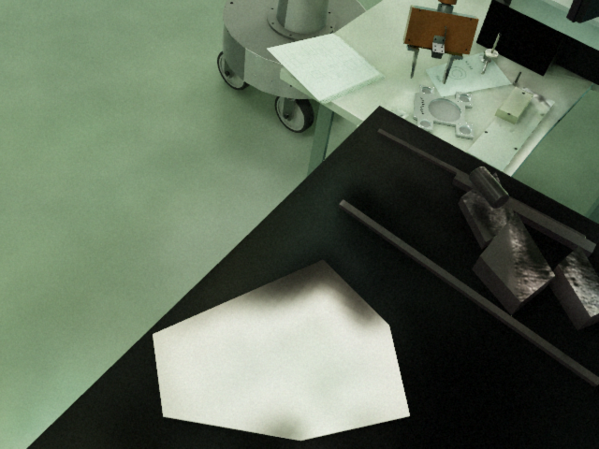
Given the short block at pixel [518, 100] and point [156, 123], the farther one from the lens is point [156, 123].
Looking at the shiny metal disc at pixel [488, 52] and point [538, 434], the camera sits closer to point [538, 434].
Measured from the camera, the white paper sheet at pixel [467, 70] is 1.7 m away.
